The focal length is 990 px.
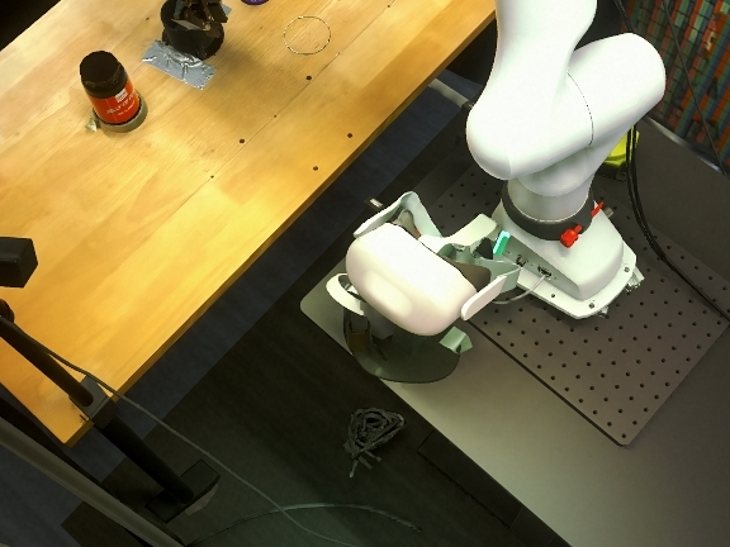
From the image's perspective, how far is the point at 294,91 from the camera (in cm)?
163.5

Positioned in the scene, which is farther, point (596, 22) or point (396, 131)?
point (396, 131)

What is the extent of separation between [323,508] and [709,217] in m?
1.11

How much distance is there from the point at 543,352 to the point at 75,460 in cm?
129.0

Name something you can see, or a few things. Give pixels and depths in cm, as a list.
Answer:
- white vr headset [434, 291]: 125.2 cm
- jelly jar [96, 66]: 152.2 cm

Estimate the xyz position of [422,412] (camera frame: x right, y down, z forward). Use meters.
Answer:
(0.083, 0.200, 1.423)

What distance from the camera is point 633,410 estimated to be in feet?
4.58

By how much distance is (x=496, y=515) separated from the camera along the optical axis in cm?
209.0

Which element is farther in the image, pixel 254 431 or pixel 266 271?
pixel 266 271

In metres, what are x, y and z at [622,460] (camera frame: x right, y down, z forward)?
(0.362, 0.262, 1.382)

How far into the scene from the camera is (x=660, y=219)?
60.19 inches

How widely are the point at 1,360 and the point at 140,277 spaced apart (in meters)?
0.23

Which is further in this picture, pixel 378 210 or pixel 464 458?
pixel 464 458

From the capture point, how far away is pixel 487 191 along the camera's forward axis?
1548 millimetres

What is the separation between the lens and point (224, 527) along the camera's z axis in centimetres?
218.2

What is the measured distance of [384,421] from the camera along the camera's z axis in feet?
7.29

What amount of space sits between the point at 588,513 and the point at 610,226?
40.2 cm

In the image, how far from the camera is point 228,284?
1520 millimetres
